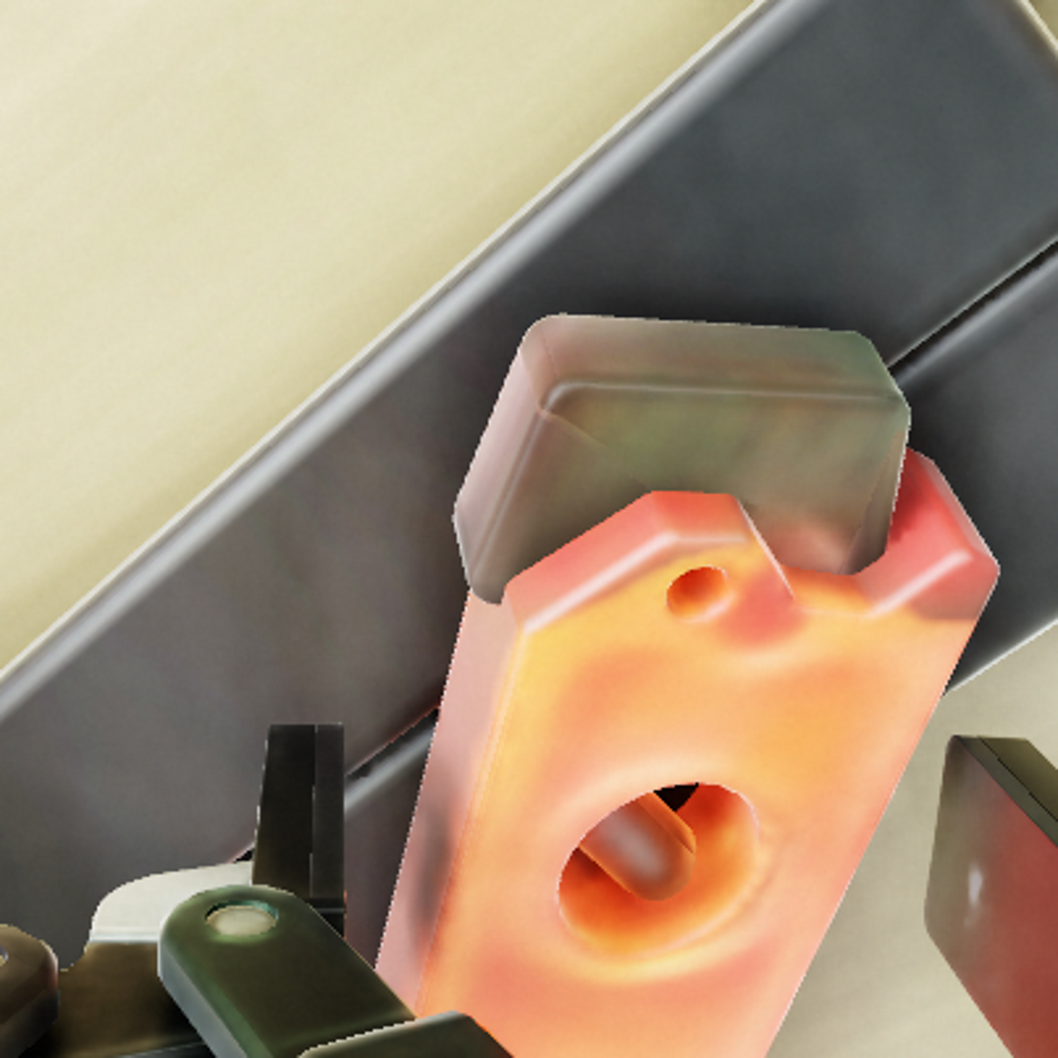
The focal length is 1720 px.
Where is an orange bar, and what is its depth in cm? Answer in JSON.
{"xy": [676, 623], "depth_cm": 14.4}
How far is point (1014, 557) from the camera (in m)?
0.163
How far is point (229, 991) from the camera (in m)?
0.112
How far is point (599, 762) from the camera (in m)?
0.154
